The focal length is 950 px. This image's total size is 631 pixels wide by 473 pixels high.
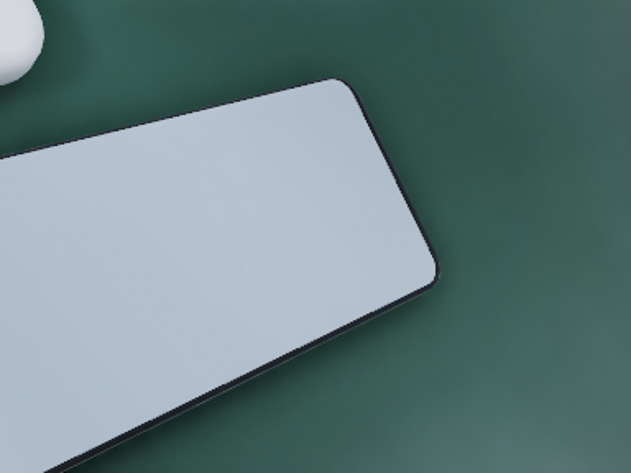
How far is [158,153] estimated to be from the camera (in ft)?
0.744

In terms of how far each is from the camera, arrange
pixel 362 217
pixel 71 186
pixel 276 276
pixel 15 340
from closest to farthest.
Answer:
pixel 15 340 < pixel 71 186 < pixel 276 276 < pixel 362 217

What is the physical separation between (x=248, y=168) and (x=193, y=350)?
0.174 feet

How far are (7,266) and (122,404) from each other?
37 millimetres

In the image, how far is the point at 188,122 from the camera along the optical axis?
236 millimetres

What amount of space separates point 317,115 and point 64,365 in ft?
0.344

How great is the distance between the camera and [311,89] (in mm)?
264

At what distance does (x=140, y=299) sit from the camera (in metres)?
0.208

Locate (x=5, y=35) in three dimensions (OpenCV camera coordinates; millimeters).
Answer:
(-68, -44, 209)

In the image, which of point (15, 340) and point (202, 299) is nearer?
point (15, 340)

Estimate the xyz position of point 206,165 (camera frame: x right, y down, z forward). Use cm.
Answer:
(-2.7, -1.8, 23.3)

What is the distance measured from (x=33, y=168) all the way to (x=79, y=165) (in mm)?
11

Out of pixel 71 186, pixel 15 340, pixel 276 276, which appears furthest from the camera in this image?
pixel 276 276

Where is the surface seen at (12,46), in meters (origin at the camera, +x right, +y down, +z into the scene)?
(-0.067, -0.042, 0.209)

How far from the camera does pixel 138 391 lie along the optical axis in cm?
19.9

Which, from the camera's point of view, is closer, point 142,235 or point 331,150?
point 142,235

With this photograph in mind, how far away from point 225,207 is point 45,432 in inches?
2.83

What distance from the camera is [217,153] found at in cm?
23.7

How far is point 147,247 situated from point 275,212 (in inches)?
1.51

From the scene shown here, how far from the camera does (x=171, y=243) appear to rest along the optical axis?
0.219 m

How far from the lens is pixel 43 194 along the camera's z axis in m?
0.205

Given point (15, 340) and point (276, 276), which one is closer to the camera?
point (15, 340)

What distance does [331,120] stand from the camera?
0.866ft
